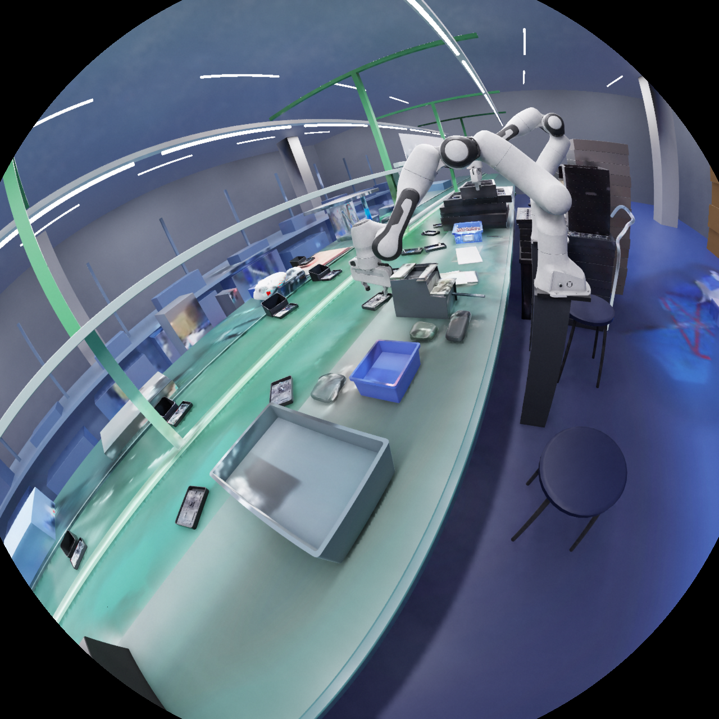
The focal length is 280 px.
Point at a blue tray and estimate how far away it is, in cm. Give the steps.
Pixel: (390, 366)
Endpoints: (370, 397), (401, 341)
Size in the image = √((401 - 370)² + (397 - 341)²) = 64 px
Actual size ≈ 16.9 cm
Depth = focal length · actual size / size in the image = 280 · 16.9 / 64 = 73.9 cm
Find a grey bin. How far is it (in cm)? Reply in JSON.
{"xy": [285, 458], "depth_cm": 53.5}
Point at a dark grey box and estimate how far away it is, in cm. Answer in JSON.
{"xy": [421, 290], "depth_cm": 83.7}
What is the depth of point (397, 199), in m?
0.753
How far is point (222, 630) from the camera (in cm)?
29.2
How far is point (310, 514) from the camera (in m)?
0.418
